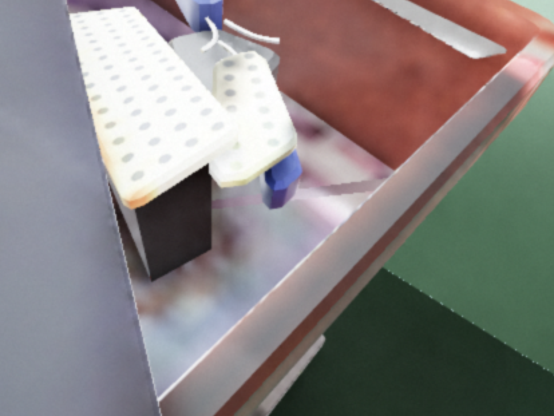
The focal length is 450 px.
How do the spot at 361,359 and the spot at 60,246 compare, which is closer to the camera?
The spot at 60,246.
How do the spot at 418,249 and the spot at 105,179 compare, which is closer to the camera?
The spot at 105,179.
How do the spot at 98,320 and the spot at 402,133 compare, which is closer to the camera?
The spot at 98,320.
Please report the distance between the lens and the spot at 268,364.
About 80 mm.
